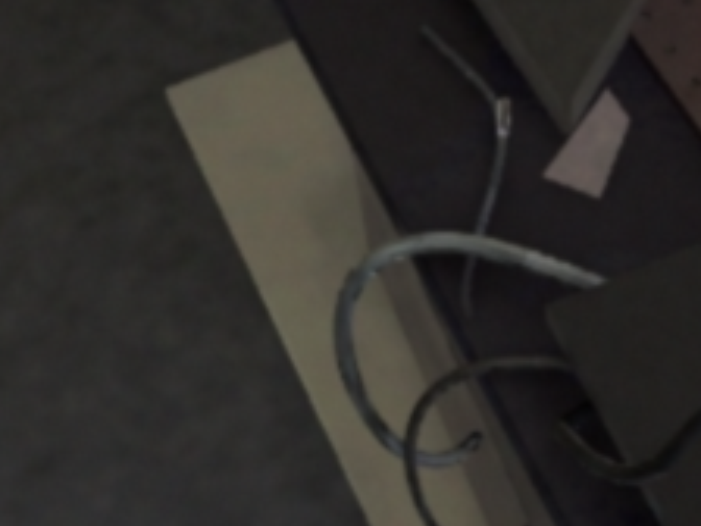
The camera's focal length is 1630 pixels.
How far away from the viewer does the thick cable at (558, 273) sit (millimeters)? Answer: 782 millimetres
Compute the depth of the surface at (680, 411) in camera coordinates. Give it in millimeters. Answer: 719 millimetres
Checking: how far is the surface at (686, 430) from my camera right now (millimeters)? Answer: 602 millimetres
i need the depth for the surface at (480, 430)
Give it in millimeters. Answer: 1254 millimetres
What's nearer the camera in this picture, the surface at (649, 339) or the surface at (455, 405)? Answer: The surface at (649, 339)
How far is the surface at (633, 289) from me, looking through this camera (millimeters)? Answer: 753 millimetres
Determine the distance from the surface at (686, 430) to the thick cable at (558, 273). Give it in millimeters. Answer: 190 millimetres
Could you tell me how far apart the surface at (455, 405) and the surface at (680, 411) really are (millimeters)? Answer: 629 millimetres
